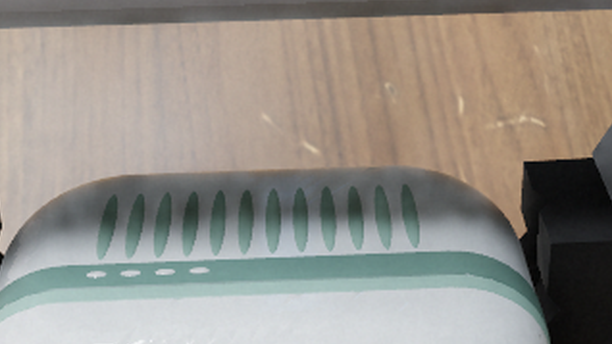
[INFO] sensor-to-point column 534, row 139 distance: 43 centimetres
[INFO] sensor-to-point column 530, row 325 distance: 13 centimetres
[INFO] sensor-to-point column 422, row 116 distance: 43 centimetres
[INFO] sensor-to-point column 357, row 196 distance: 15 centimetres
[INFO] sensor-to-point column 262, row 122 distance: 43 centimetres
[INFO] sensor-to-point column 147, row 27 distance: 46 centimetres
